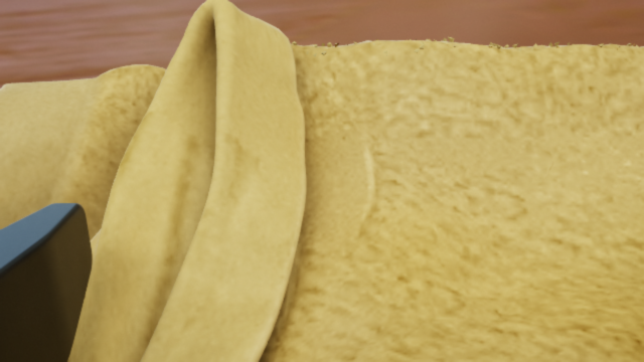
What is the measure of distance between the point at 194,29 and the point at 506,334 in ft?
0.242

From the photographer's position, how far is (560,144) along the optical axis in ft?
0.465

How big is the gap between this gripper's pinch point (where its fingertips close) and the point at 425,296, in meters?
0.017

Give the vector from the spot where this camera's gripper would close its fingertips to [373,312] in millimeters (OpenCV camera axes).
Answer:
(-2, 13, 9)

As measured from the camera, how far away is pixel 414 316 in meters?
0.120

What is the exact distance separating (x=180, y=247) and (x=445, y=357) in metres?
0.046

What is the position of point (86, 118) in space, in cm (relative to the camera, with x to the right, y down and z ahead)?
(-4.3, -1.1, 14.1)

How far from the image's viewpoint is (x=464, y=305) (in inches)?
4.80

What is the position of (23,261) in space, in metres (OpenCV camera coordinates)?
(-0.034, 0.009, 0.089)

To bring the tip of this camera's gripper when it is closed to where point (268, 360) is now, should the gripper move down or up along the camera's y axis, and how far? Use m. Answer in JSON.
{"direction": "down", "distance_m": 0.019}

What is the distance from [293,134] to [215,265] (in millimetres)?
28

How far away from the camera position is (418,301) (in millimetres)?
122

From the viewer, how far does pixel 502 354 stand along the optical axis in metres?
0.111

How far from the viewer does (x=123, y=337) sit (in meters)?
0.118

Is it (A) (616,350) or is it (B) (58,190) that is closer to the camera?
(A) (616,350)

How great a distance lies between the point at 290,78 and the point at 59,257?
55mm

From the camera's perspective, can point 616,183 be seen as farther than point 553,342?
Yes

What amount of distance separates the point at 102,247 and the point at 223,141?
26 millimetres

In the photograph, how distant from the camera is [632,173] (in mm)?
138

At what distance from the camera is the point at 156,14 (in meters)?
0.214

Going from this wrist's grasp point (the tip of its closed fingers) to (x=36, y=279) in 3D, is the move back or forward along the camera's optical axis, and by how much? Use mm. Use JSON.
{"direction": "back", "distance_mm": 20}

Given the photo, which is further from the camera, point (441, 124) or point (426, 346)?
point (441, 124)

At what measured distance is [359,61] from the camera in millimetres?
145

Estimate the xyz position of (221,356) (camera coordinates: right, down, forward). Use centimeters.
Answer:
(-1.4, 2.5, 11.1)
